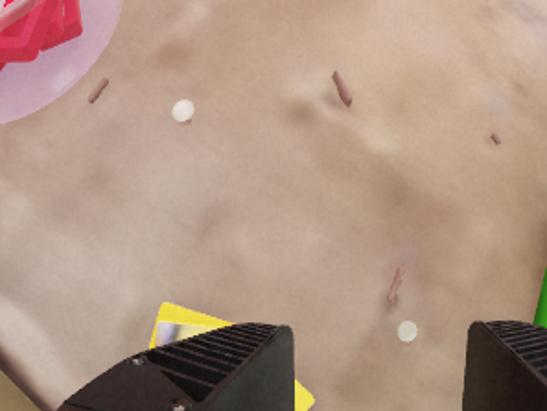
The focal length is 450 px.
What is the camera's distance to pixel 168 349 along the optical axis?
88 mm

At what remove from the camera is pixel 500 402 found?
0.243ft

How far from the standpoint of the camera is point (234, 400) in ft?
0.237

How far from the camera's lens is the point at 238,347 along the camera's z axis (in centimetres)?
9.1

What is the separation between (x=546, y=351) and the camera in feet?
0.232
